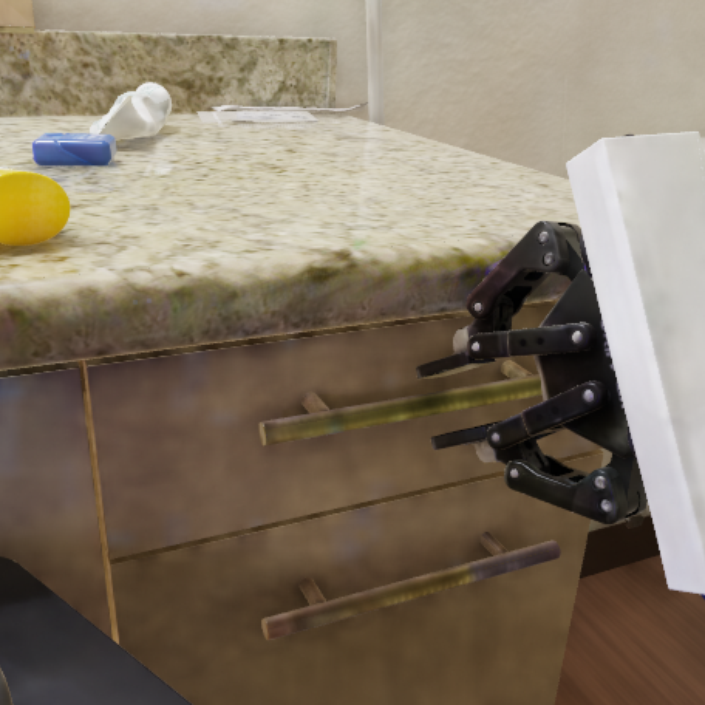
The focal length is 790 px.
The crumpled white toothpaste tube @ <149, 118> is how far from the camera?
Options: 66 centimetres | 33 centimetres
66 centimetres
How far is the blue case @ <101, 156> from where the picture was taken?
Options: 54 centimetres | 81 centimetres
54 centimetres
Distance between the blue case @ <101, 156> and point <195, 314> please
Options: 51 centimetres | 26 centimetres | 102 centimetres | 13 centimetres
26 centimetres
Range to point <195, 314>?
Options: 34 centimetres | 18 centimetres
34 centimetres
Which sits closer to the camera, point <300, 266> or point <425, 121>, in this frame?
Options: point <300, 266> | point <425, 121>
point <300, 266>
